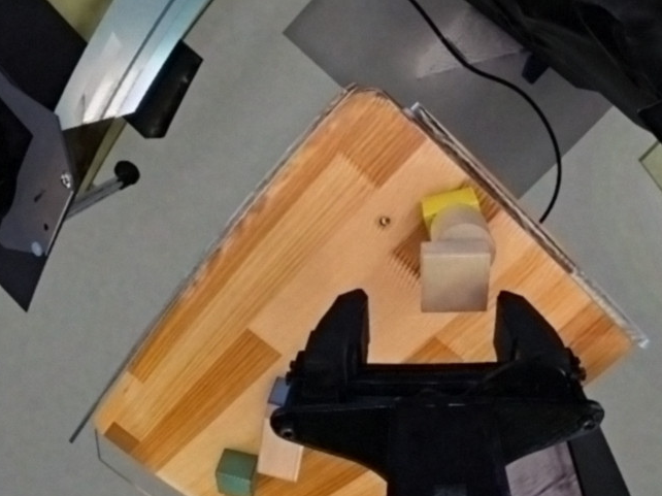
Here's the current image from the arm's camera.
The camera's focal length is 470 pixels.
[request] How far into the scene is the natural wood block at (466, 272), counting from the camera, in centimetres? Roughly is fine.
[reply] around 20 centimetres
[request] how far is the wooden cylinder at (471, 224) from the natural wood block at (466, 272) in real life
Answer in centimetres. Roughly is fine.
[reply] around 2 centimetres
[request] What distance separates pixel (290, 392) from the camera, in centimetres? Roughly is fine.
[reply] around 15 centimetres
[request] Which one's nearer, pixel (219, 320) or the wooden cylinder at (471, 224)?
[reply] the wooden cylinder at (471, 224)
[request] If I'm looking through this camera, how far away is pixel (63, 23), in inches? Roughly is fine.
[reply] around 24 inches
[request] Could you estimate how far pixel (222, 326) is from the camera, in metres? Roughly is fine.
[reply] around 0.32 metres
